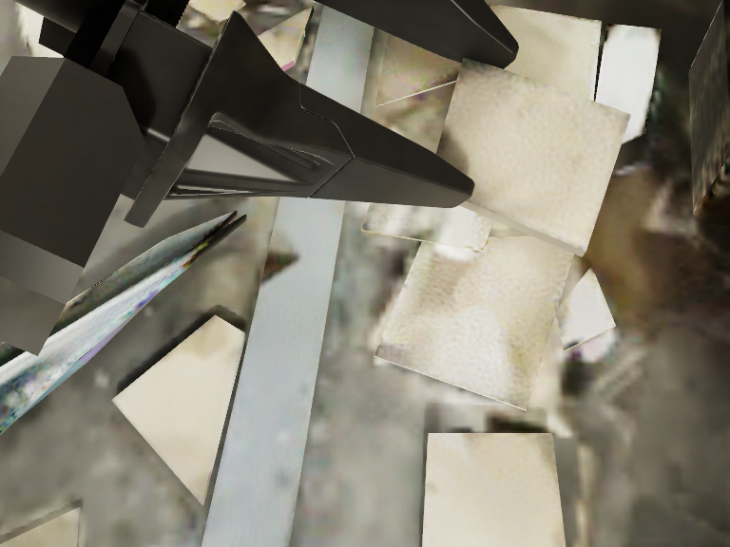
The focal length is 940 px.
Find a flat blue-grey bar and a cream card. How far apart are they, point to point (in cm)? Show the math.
Flat blue-grey bar: at (246, 518), depth ≈ 25.0 cm
Cream card: at (498, 134), depth ≈ 23.8 cm
Offset across the image ≈ 12.0 cm
Depth offset = 25.0 − 23.8 = 1.2 cm
Total distance = √(offset across the image² + depth offset²) = √(12.0² + 1.2²) = 12.1 cm
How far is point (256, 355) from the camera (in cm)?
26.8
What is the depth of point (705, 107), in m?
0.28
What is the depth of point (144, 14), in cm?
18.3
